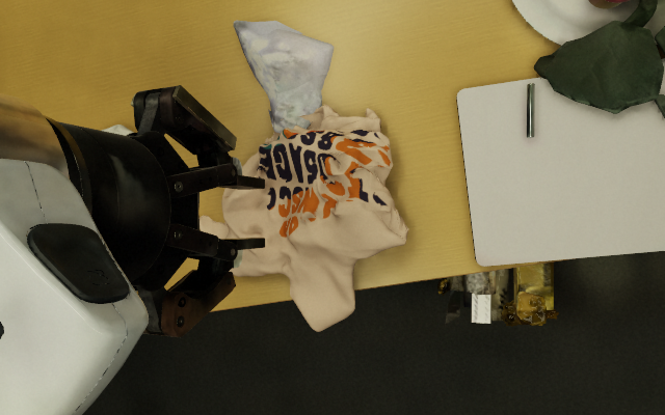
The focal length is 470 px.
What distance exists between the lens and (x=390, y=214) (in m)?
0.494

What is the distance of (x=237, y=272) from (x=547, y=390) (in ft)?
3.267

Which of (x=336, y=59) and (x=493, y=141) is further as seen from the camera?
(x=336, y=59)

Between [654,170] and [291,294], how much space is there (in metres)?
0.413

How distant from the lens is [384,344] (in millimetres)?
1274

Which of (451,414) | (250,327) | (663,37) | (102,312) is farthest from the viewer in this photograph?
(250,327)

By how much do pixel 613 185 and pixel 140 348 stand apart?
132.2 cm

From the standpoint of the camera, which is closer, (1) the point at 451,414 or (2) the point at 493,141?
(2) the point at 493,141

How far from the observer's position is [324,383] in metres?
1.301

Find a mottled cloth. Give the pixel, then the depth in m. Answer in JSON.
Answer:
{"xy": [269, 44], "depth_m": 0.557}

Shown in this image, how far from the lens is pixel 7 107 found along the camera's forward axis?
0.160 m

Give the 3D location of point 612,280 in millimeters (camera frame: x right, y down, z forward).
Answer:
(694, 182, 1177)

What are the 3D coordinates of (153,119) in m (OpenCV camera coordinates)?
(-0.096, -0.047, 0.255)

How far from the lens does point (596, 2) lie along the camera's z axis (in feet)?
1.632

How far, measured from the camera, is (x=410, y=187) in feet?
1.781

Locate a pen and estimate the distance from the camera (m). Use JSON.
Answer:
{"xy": [530, 116], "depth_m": 0.506}

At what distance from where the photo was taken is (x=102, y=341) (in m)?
0.134

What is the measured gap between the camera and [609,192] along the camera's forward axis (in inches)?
19.62

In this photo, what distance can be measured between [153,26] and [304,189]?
306 millimetres
